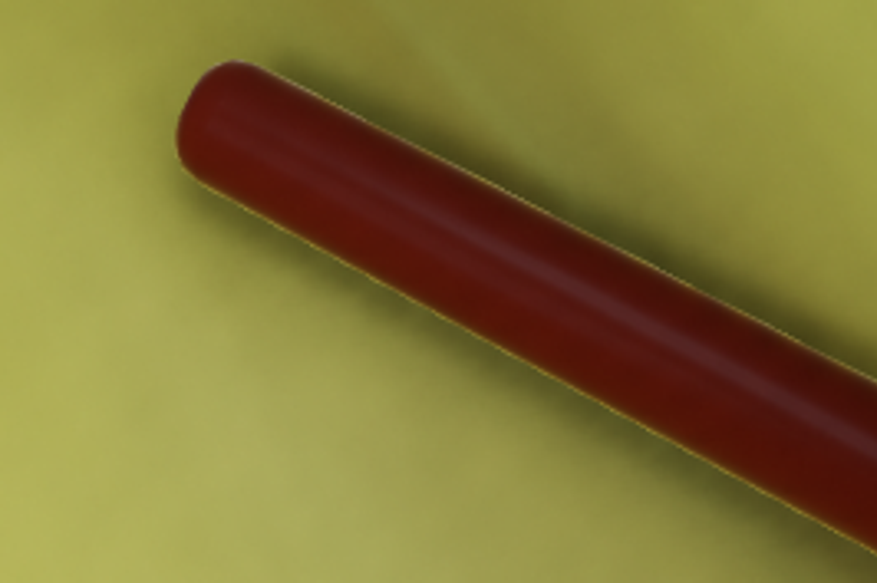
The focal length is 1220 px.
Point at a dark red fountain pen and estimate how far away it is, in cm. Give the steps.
Pixel: (364, 212)
Endpoints: (570, 385), (639, 258)
Apparent span = √((639 − 570)² + (385 − 258)²) = 145 px
True span ≈ 1.2 cm
Distance from the camera = focal length × true span ÷ apparent span = 1220 × 1.2 ÷ 145 = 10.1 cm
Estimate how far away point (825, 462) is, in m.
0.099
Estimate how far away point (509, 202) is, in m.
0.103
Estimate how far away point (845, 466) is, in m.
0.099
